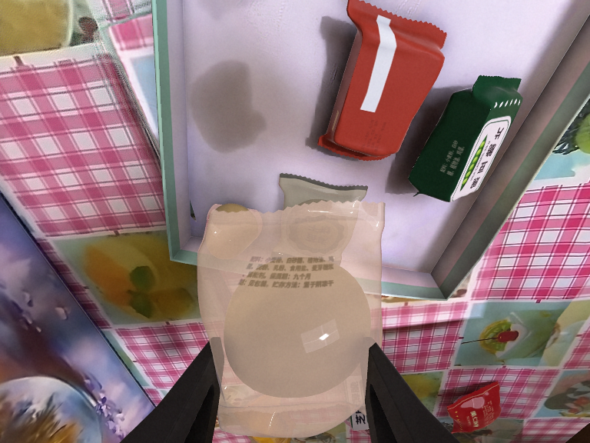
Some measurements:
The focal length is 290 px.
### what is distance of the red snack pack at (382, 103) to the camera
Answer in a sentence.
The depth is 164 millimeters.

### What's the camera's distance to the green snack pack at (458, 147)? Answer in a sentence.
It's 170 millimeters away.

### Which is farther from the spot the photo was taken from, the translucent snack packet at (309, 324) or the surface at (540, 151)? Answer in a sentence.
The surface at (540, 151) is further away.

### how far is the translucent snack packet at (309, 324) from the surface at (483, 85) in real life
Answer in a sentence.
It's about 159 millimeters.

